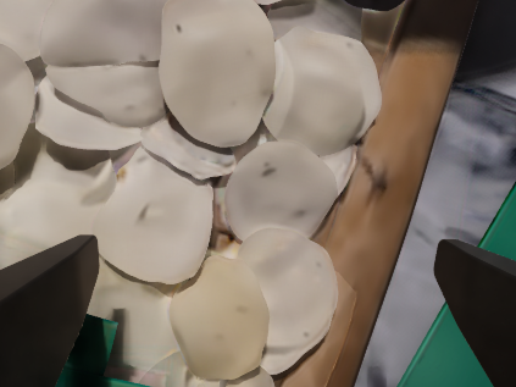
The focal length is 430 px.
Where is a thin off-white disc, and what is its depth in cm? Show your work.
Position in the image: (231, 66)
Opposite edges: (159, 63), (275, 68)
Size in the image = sqrt((275 - 159)^2 + (68 - 63)^2) = 116 px
True size ≈ 4.0 cm
Distance from the camera = focal length * true size / size in the image = 430 * 4.0 / 116 = 14.8 cm
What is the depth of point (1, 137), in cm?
13.0
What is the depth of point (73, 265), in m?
0.091
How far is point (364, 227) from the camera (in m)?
0.170
